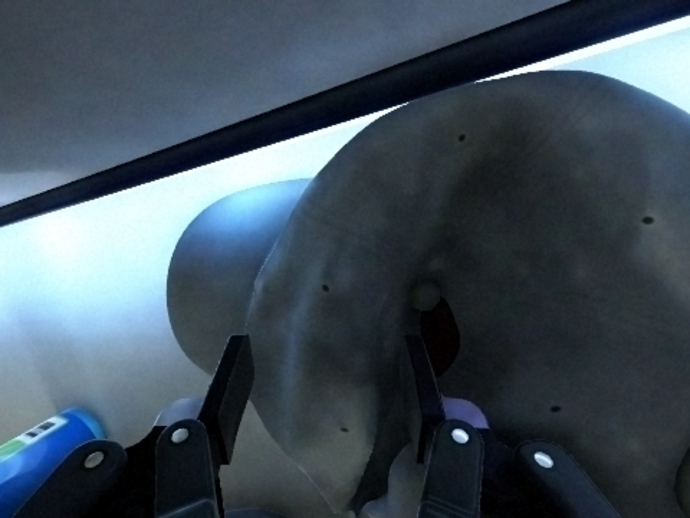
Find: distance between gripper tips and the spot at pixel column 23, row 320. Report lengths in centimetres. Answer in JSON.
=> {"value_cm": 36.5}
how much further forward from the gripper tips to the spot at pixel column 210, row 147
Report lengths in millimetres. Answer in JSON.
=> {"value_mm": 51}
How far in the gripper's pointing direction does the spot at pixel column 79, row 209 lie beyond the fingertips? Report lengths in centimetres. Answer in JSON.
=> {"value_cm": 15.2}
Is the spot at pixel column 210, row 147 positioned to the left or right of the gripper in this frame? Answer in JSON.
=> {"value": "left"}
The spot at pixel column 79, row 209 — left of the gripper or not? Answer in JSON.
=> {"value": true}
